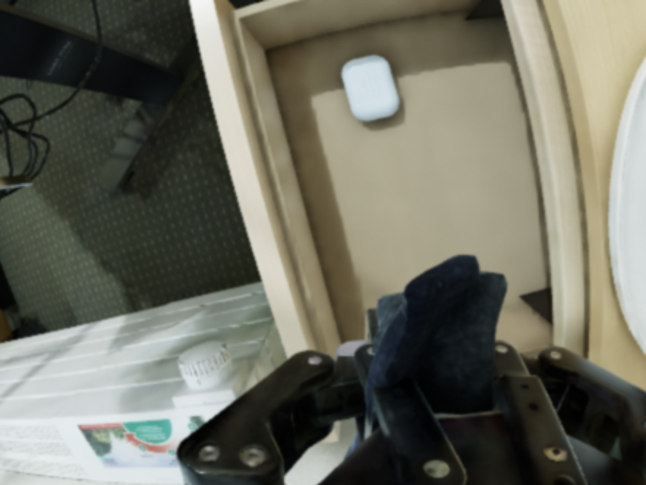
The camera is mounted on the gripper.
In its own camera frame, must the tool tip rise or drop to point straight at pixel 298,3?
The answer is up.
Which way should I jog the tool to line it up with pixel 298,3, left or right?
Left, as far as I can tell.
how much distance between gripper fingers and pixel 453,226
Roughly 9.1 inches.
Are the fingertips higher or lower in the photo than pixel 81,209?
In the photo, the fingertips appear lower than pixel 81,209.
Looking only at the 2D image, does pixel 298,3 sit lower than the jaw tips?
No.
